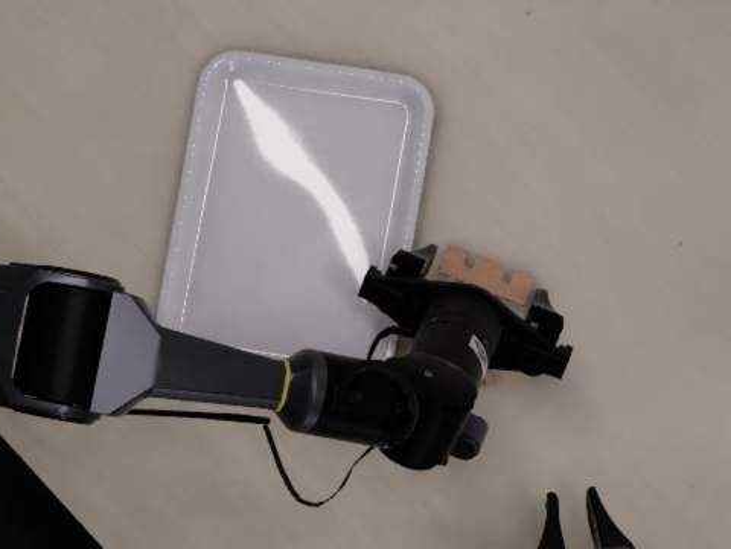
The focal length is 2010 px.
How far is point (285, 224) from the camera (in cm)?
163.4
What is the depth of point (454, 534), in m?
1.594
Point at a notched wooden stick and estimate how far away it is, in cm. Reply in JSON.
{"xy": [520, 288], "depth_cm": 160.6}
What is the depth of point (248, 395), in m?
1.322
